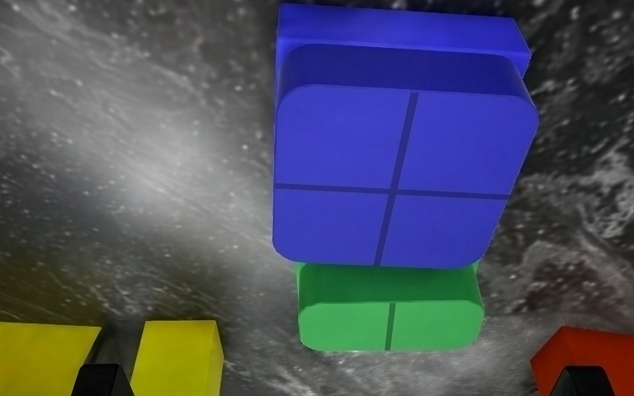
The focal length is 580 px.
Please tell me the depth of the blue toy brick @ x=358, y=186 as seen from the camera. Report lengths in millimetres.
147 millimetres.
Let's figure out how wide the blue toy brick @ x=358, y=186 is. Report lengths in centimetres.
I'd estimate 6.1 centimetres.
